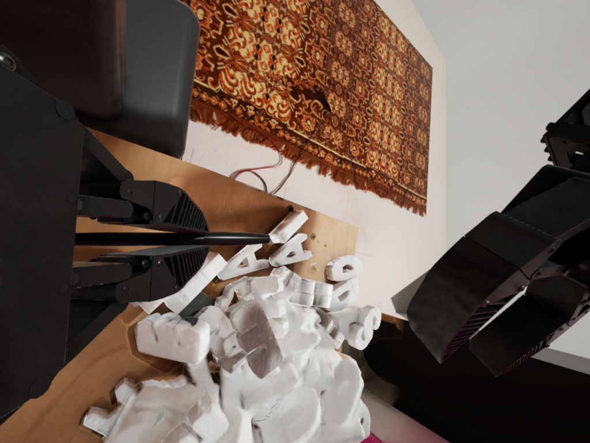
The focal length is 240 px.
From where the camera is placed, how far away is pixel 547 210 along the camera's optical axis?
11.5 centimetres

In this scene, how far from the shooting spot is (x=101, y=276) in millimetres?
89

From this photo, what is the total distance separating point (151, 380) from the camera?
0.213 meters

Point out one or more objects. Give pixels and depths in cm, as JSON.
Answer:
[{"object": "black pen", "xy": [194, 238], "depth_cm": 17.6}, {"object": "white block letter", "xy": [231, 269], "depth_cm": 25.2}]

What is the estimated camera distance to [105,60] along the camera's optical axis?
13.99 inches

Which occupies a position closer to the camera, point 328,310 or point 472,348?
point 472,348

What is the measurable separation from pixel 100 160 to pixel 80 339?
65 millimetres

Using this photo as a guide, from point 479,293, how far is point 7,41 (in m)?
0.592

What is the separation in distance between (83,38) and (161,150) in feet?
0.980

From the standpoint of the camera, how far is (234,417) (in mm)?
198

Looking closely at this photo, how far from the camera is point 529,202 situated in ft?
0.402

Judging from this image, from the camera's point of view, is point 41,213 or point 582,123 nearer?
point 41,213

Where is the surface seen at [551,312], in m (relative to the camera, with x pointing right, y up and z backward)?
(0.191, -0.068, -0.177)

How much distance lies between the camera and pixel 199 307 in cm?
24.1

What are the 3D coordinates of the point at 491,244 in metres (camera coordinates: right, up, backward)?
(0.095, -0.011, -0.115)

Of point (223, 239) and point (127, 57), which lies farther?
point (127, 57)

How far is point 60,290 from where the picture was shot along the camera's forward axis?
63mm

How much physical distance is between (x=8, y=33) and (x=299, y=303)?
512 mm
